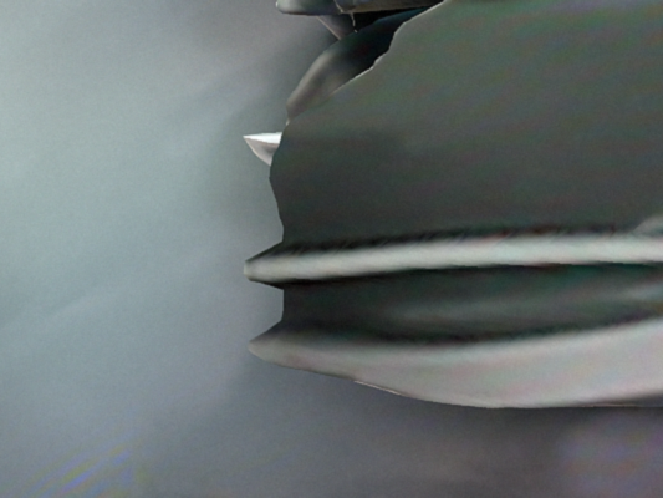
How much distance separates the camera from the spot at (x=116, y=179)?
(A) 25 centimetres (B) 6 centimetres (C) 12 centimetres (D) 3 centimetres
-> A
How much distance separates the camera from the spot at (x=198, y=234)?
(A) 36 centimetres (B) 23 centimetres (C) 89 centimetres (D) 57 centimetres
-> B
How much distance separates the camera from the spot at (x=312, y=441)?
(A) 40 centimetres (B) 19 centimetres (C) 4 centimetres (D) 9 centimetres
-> B
